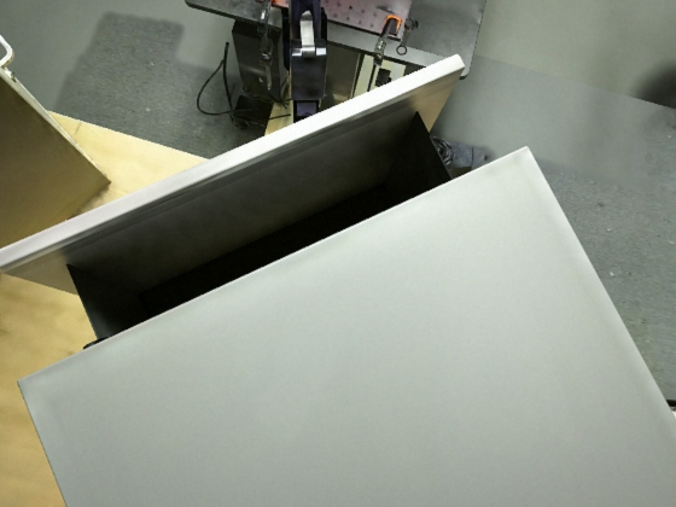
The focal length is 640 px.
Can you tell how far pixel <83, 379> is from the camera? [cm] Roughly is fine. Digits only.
41
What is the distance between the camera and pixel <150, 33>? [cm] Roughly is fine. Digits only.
212
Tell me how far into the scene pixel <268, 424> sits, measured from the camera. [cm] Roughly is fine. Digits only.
42
